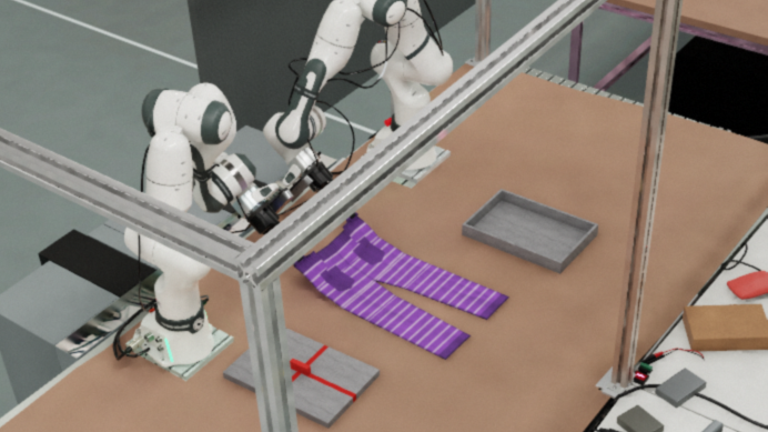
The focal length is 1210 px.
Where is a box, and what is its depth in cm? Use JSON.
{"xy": [495, 223], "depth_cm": 356.3}
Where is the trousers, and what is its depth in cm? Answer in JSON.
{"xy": [359, 292], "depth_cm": 336.0}
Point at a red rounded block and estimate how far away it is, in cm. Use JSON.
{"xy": [754, 289], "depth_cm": 325.0}
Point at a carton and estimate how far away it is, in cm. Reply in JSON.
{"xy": [713, 327], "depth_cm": 311.8}
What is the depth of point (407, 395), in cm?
305.6
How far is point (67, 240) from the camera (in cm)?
392.6
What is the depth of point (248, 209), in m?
3.323
